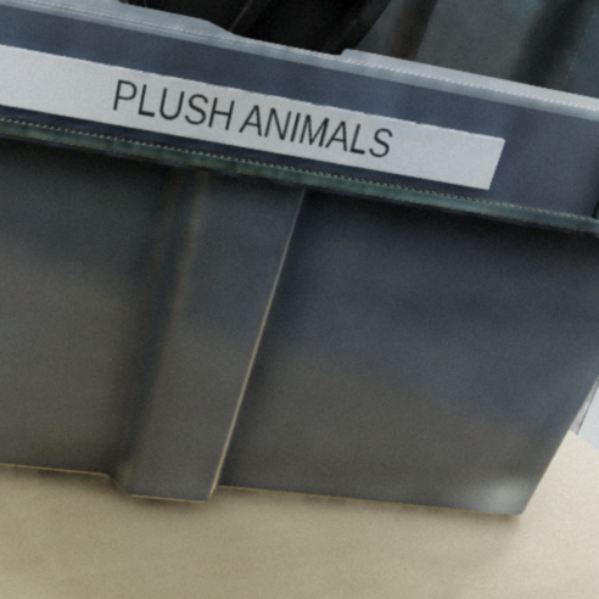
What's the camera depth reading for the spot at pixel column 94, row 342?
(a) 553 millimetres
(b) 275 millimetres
b

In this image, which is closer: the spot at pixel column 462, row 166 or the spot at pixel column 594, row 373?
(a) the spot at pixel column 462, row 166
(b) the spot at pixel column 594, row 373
a

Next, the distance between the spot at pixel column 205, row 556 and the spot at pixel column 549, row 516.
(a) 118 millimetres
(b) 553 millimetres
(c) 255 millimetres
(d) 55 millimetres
a

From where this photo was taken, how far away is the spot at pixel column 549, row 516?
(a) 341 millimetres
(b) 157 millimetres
a

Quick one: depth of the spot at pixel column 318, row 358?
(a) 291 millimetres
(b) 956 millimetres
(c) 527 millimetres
a

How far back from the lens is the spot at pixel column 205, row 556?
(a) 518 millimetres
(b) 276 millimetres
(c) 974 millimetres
b

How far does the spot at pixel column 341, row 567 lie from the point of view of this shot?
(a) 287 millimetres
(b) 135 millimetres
a

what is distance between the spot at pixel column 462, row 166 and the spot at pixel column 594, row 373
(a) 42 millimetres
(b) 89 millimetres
b

